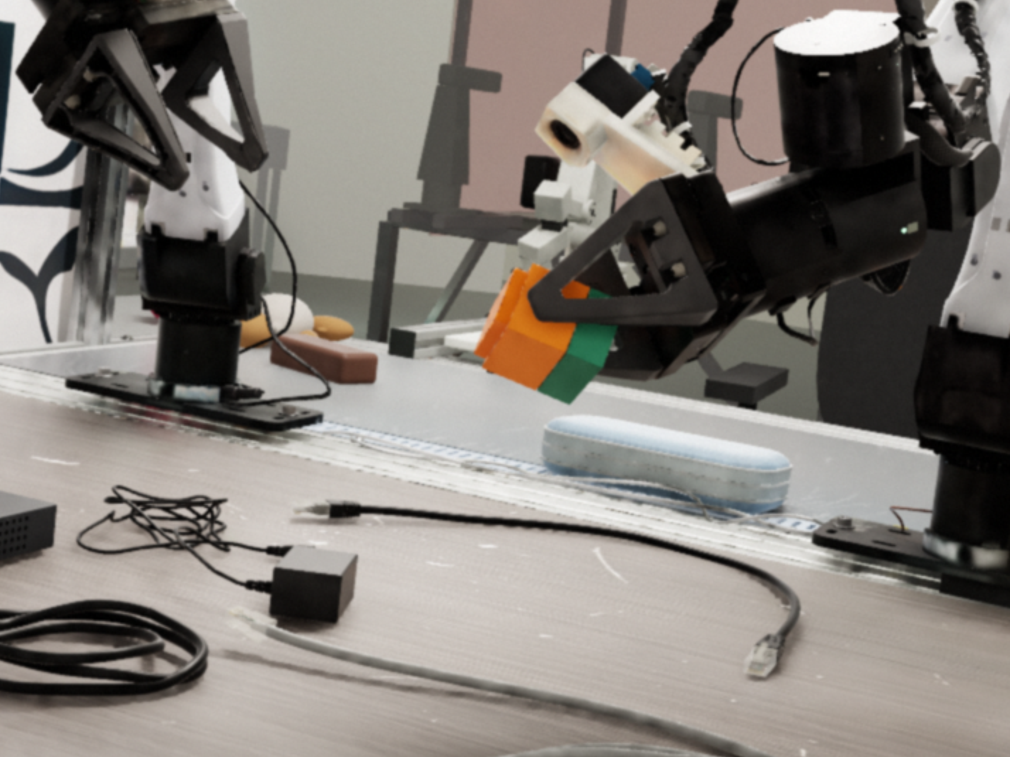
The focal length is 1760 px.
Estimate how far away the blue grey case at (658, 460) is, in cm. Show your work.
True size ~ 18.3 cm
Edges: (543, 438), (789, 487)
Apparent size = sqrt((789 - 543)**2 + (487 - 438)**2) = 251 px
Distance = focal length * true size / apparent size = 1760 * 18.3 / 251 = 128.3 cm
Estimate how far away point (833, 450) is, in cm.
156.4
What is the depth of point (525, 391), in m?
1.697
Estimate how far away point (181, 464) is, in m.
1.204
